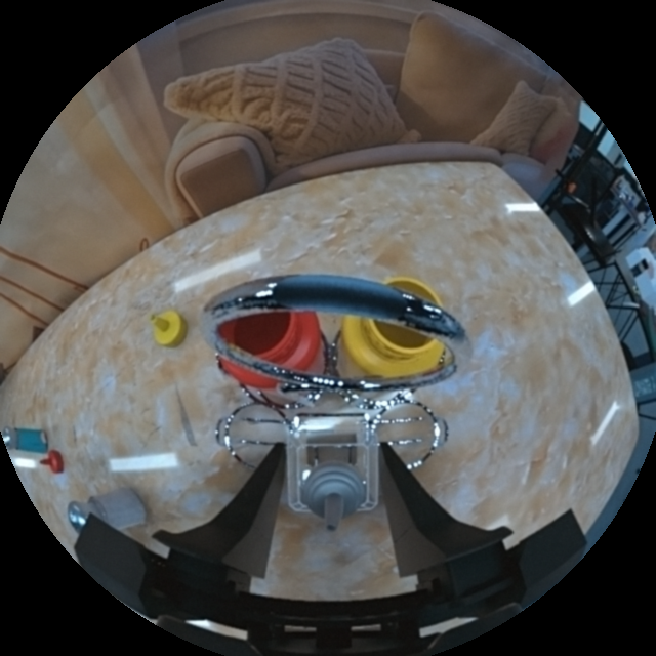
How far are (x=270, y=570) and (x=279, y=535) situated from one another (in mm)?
49

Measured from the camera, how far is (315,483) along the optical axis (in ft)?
0.207

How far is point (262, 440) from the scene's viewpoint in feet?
0.604

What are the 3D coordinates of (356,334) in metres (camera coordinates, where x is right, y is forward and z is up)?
(0.011, 0.093, -0.003)

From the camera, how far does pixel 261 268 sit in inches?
9.57

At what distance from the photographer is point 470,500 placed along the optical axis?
15.6 cm

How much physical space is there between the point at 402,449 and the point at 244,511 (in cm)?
15.2

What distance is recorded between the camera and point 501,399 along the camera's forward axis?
0.622ft

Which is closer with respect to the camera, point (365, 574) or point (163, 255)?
point (365, 574)

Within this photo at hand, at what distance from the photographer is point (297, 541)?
15.0cm

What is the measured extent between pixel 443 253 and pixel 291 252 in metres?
0.177

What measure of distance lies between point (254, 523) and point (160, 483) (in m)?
0.196

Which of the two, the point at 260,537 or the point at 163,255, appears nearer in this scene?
the point at 260,537

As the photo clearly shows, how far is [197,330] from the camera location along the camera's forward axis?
219mm

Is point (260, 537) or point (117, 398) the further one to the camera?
point (117, 398)

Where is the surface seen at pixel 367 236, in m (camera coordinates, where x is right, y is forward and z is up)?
(0.045, 0.256, 0.106)

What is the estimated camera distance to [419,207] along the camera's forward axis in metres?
0.276
